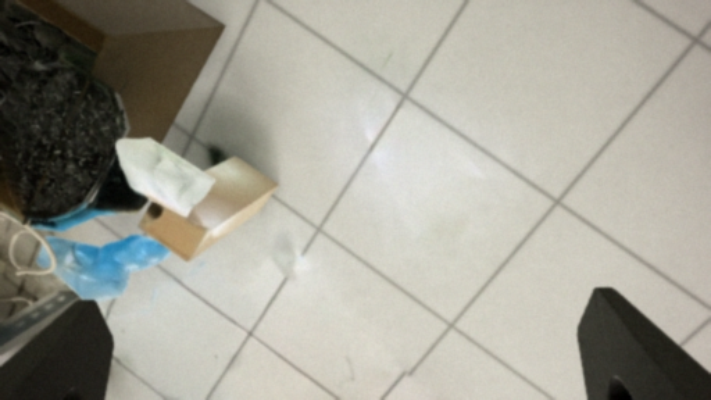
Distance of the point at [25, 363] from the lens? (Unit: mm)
Maybe 89 mm.
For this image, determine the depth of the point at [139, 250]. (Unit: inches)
About 39.4 in.
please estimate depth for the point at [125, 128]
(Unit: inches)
It's 30.4 in away.
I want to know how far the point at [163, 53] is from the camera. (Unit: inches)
Its depth is about 35.3 in.
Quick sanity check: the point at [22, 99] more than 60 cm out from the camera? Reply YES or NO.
YES
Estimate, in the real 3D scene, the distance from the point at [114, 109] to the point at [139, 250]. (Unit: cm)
About 31.9 cm, straight-line.
